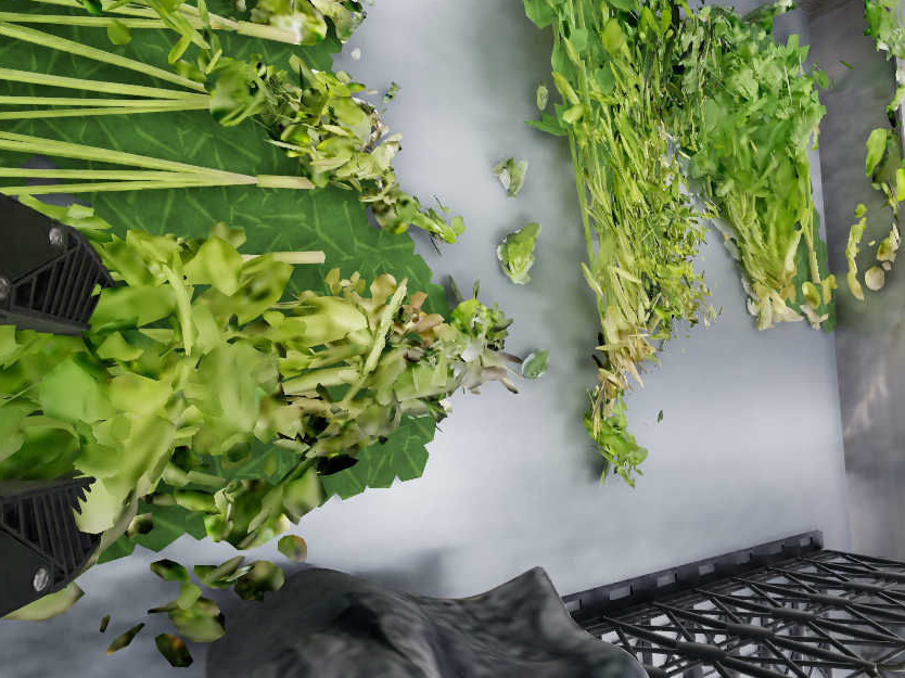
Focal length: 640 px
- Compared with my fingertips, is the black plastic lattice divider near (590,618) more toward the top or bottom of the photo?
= bottom
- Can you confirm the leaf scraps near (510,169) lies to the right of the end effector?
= yes
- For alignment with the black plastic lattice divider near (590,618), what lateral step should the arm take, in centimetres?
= 18.7 right
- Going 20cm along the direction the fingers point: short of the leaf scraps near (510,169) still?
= no
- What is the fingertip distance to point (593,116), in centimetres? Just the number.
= 26.7
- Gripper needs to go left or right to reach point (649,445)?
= right
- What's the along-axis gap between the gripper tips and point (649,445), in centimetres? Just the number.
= 21.6
